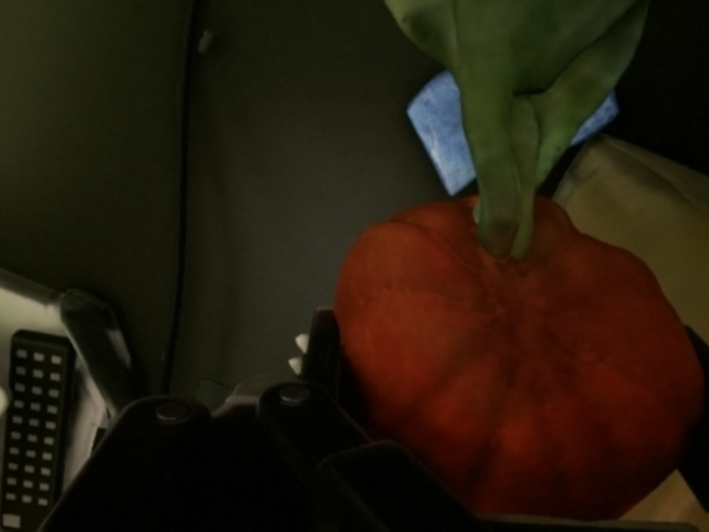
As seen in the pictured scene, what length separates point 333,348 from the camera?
0.14 meters

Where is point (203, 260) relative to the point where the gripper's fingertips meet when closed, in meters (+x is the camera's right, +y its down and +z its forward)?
(-0.134, -0.020, 0.329)

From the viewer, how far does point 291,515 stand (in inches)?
4.74

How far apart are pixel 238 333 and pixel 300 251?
0.07m

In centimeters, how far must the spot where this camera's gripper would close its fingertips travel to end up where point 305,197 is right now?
32.6

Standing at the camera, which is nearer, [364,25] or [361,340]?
[361,340]

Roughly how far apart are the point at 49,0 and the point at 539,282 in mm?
412

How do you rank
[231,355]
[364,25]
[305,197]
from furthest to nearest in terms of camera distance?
1. [231,355]
2. [305,197]
3. [364,25]

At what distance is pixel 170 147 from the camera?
476mm

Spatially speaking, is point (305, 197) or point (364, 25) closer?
point (364, 25)

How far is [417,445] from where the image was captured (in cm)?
12.5

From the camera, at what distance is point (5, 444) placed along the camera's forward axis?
1.747 ft

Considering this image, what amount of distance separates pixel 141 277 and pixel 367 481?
1.438 feet

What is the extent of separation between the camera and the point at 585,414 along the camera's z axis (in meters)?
0.12

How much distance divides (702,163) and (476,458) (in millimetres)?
419

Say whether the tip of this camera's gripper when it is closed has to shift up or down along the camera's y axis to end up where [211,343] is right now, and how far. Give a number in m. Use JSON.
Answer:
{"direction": "down", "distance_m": 0.038}

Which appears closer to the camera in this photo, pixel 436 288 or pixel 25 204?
pixel 436 288

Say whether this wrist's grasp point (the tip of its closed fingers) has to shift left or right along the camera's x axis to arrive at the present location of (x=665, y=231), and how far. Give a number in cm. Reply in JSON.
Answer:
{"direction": "right", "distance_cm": 10.5}

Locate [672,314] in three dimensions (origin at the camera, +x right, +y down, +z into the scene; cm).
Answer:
(6.0, 0.9, 14.1)

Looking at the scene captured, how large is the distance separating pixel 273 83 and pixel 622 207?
0.22m

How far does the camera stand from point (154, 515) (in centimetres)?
9.6

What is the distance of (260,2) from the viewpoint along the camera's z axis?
1.467ft

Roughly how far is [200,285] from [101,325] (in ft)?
0.23

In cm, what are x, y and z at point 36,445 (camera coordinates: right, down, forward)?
(-22.9, 12.9, 53.1)

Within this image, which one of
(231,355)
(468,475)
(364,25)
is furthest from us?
(231,355)

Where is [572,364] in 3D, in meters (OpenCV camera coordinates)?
(0.038, 0.017, 0.131)

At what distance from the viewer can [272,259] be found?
501 mm
